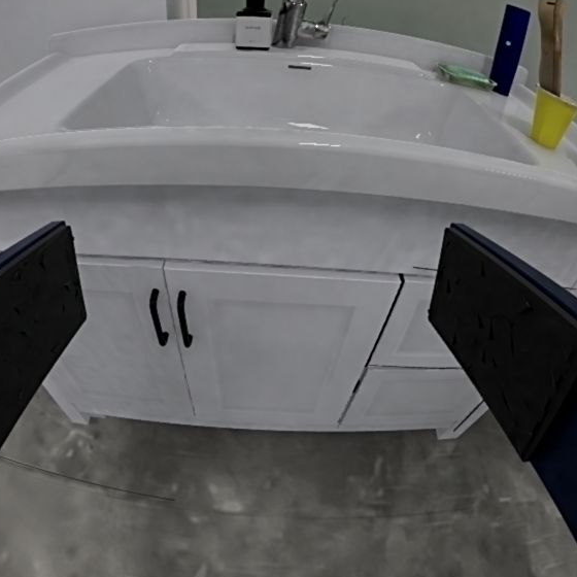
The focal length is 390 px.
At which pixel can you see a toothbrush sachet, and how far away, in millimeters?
(548,32), 338 millimeters

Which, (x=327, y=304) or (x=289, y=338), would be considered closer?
(x=327, y=304)

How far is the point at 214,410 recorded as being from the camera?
0.712m

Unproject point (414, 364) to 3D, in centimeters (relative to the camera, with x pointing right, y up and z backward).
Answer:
(20.7, -12.3, -60.9)

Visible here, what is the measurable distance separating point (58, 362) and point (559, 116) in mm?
876

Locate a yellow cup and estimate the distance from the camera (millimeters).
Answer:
[544, 128], 430 millimeters

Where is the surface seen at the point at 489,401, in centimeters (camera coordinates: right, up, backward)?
(3.9, -2.1, -6.6)

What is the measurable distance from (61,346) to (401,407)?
2.449 ft

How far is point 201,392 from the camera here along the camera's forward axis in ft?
2.155

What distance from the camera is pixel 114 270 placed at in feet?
1.446

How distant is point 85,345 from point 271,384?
31.8cm

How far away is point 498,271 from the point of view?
0.066 metres

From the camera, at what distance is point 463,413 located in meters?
0.768

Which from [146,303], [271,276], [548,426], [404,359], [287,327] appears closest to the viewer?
[548,426]

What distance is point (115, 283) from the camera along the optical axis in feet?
1.501

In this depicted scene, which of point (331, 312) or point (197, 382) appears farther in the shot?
point (197, 382)

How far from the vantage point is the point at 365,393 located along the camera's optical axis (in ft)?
2.196

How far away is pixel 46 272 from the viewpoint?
69 mm

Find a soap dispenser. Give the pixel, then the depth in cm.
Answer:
(251, 38), 56.7 cm

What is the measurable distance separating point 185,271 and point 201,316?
0.084m

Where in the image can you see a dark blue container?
(516, 31)

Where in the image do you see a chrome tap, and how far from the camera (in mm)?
(293,25), 572 mm
